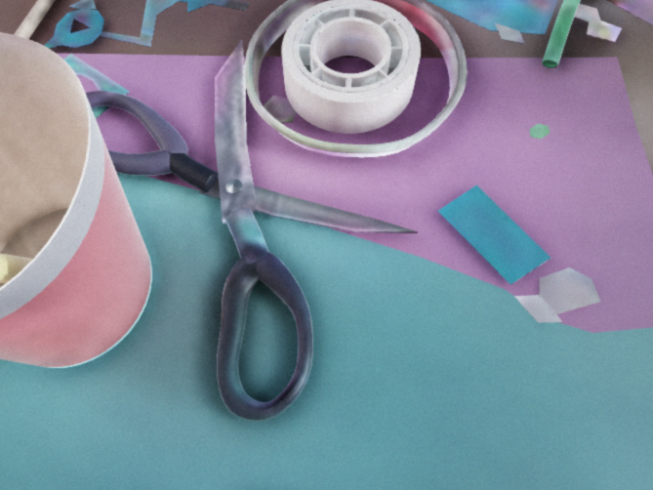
Whats the length of the blue paper scrap @ (478, 227)
Report lengths in metres. Answer: around 0.034m
Report the depth value at the blue paper scrap @ (478, 227). Report lengths in metres. Answer: around 0.190m
What depth would a depth sensor at the camera report for the thin ring @ (292, 11)? Report lengths in metres. Answer: around 0.239m
Find the real distance, not the image one, between the white tape roll @ (363, 110) and the scissors @ (242, 222). Report lengths in metres. Answer: around 0.059m
